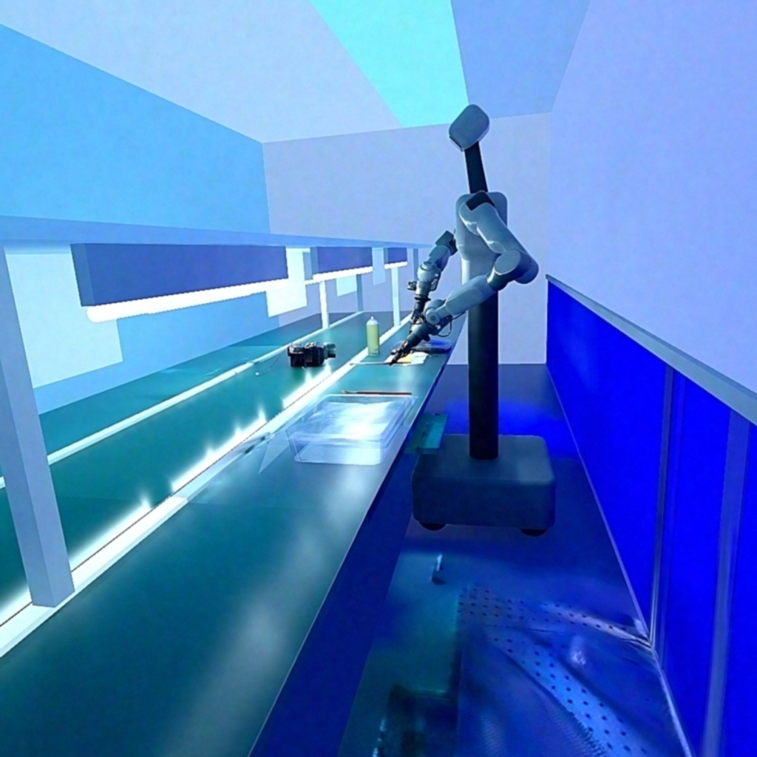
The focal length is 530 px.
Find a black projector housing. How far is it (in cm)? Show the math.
Pixel: (301, 352)
Edges: (287, 354), (335, 354)
Apparent size = 335 - 287 = 48 px
True size ≈ 22.8 cm
Depth = focal length * true size / apparent size = 530 * 22.8 / 48 = 251.8 cm
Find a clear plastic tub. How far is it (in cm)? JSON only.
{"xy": [356, 422], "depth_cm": 143.0}
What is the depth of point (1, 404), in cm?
72.4
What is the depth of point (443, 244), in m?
2.61
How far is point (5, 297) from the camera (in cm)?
71.5
